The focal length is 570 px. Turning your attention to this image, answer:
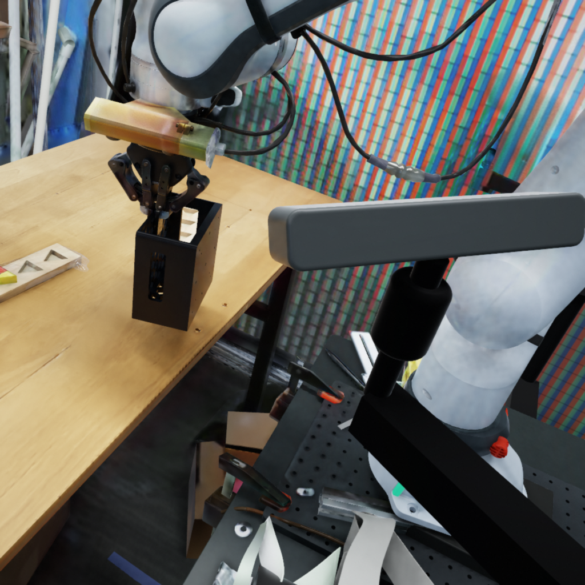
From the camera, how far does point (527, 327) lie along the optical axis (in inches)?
20.32

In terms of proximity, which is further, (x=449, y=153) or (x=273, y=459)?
(x=449, y=153)

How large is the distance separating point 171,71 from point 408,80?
1.023m

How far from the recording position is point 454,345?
65.7 centimetres

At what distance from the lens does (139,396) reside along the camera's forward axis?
2.392 feet

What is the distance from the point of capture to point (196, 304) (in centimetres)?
79.7

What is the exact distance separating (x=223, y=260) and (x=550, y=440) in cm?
64.7

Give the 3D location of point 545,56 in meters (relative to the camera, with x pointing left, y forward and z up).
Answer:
(-0.563, 1.272, 0.526)

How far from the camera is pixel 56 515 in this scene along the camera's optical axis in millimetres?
1385

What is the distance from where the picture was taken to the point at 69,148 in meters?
1.274

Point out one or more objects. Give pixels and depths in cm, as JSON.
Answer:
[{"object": "black holder", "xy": [174, 259], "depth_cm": 71.6}, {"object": "wooden block", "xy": [21, 271], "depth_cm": 84.2}]

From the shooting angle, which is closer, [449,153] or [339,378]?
[339,378]

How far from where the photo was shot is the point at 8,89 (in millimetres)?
1767

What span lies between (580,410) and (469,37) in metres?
1.059

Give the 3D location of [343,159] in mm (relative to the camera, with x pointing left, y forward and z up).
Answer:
(-140, 1560, 365)

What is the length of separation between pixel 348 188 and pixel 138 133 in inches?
41.48

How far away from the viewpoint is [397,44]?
1377 mm

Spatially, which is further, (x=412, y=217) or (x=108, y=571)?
(x=108, y=571)
